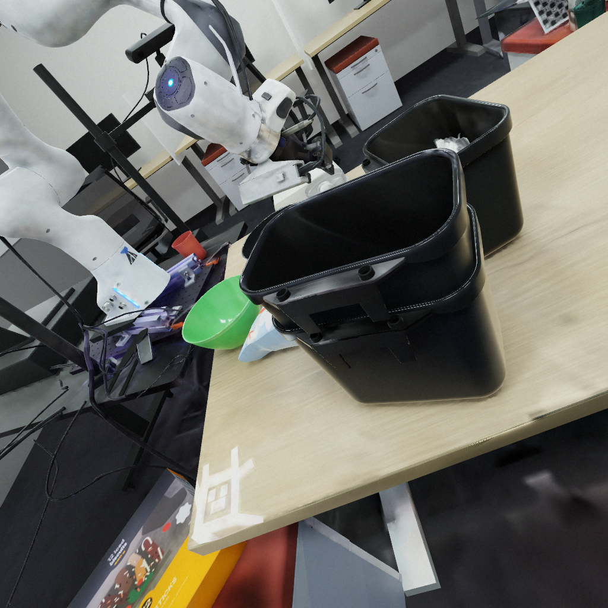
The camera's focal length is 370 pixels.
Is the thick cable near (119,428) or is the spot at (162,54) the farther one from the camera? the spot at (162,54)
Is the spot at (141,363) or is the spot at (158,570) the farther one from the camera? the spot at (141,363)
Is the spot at (312,510) or is the spot at (178,271) the farther one from the camera? the spot at (178,271)
Is the spot at (278,126) or is the spot at (422,400) the farther one from the camera? the spot at (278,126)
Could you tell me how far apart the thick cable near (119,428) and the spot at (422,400) really are? 74.8 cm
Distance of the spot at (178,271) relative to the spot at (162,54)? 60.6 cm
